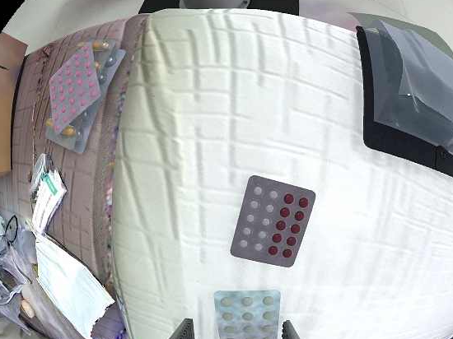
For the pill blister pack at <284, 206>, is its width over 1 inch? Reply YES or NO.
=> YES
How far apart, point to point, are the black rectangular holder at <411, 111> and the pill blister pack at <284, 206> (inches)?
=> 4.7 inches
Camera distance of the pink pill blister pack at <72, 76> (inches)?
=> 4.3 inches
